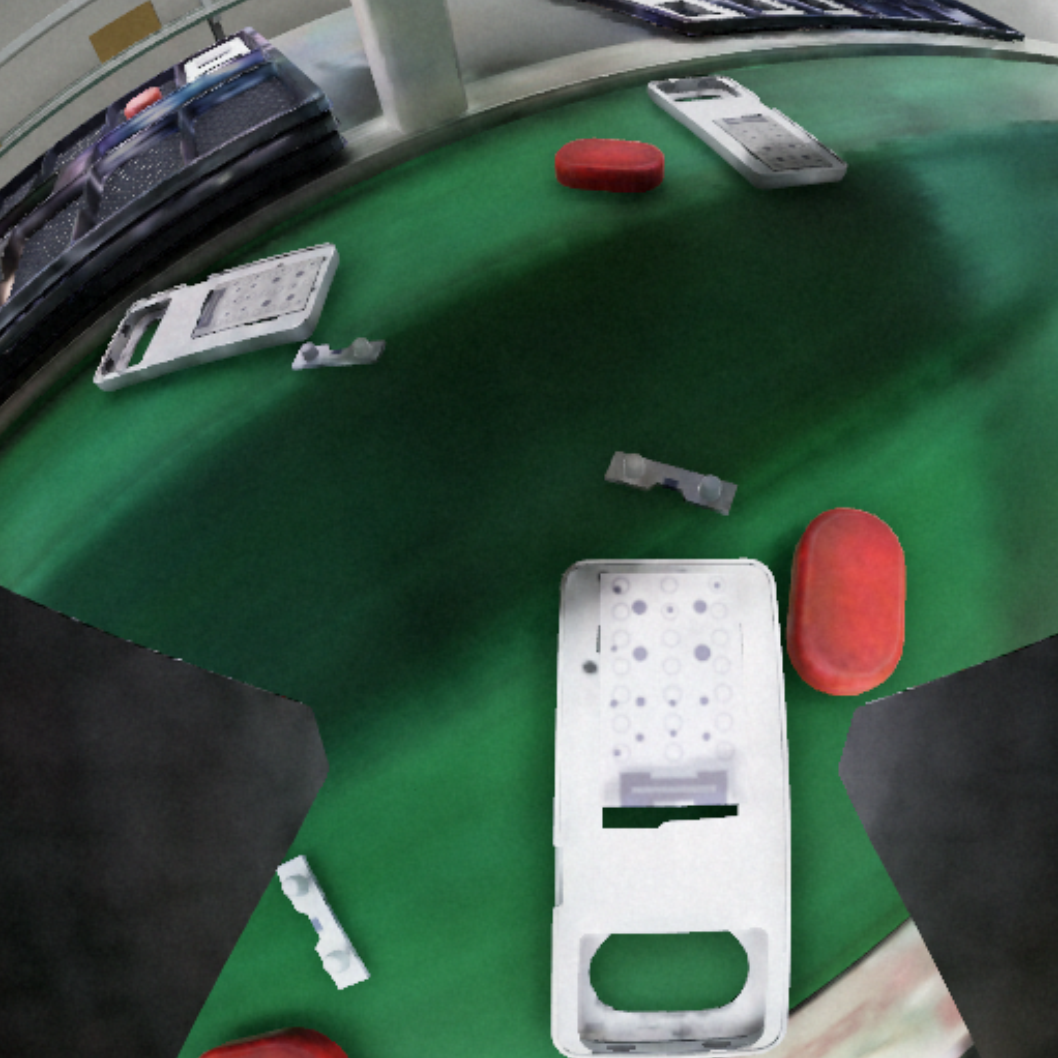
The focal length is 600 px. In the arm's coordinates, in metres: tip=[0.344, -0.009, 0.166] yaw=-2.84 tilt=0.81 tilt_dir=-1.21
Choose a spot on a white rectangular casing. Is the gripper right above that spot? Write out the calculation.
White rectangular casing: pixel (632, 866)
Where the gripper would land: (607, 784)
Error right in the image ~ 0.006 m
Error up in the image ~ -0.022 m
Image right, in the arm's axes = (cos(yaw), sin(yaw)) = (cos(-2.84), sin(-2.84)) = (-0.955, -0.297)
Image up, in the arm's axes = (-sin(yaw), cos(yaw)) = (0.297, -0.955)
Move = error right * image right + error up * image up = 0.006 * (-0.955, -0.297) + (-0.022) * (0.297, -0.955) = (-0.012, 0.019) m
New position = tip + move = (0.344, -0.009) + (-0.012, 0.019) = (0.332, 0.010) m
Distance to move = sqrt((-0.012)**2 + 0.019**2) = 0.022 m
Lined up (within 0.02 m)? 0.022 >= 0.02, so no
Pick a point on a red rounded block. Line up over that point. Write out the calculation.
Red rounded block: pixel (854, 611)
Where the gripper would land: (607, 784)
Error right in the image ~ 0.070 m
Error up in the image ~ 0.043 m
Image right, in the arm's axes = (cos(yaw), sin(yaw)) = (cos(-2.84), sin(-2.84)) = (-0.955, -0.297)
Image up, in the arm's axes = (-sin(yaw), cos(yaw)) = (0.297, -0.955)
Move = error right * image right + error up * image up = 0.070 * (-0.955, -0.297) + 0.043 * (0.297, -0.955) = (-0.054, -0.062) m
New position = tip + move = (0.344, -0.009) + (-0.054, -0.062) = (0.290, -0.071) m
Distance to move = sqrt((-0.054)**2 + (-0.062)**2) = 0.082 m
Lined up before the move (within 0.02 m)? 0.082 >= 0.02, so no
